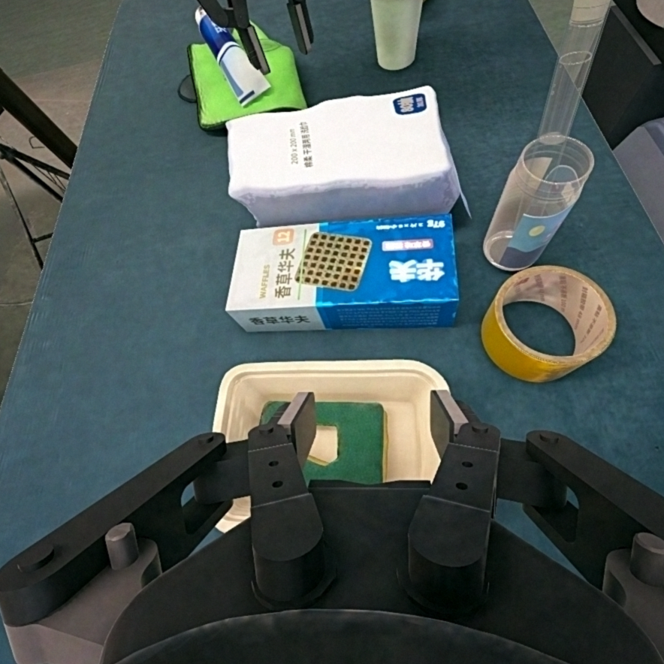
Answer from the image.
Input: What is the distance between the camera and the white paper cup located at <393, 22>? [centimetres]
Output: approx. 44.2 cm
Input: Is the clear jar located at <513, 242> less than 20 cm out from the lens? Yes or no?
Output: no
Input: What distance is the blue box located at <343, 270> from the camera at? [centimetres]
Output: approx. 31.1 cm
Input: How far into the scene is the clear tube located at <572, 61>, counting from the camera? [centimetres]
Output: approx. 20.6 cm
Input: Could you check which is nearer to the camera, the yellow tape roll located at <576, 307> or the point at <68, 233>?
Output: the yellow tape roll located at <576, 307>
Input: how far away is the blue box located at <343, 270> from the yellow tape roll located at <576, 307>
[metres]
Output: approx. 0.213 m
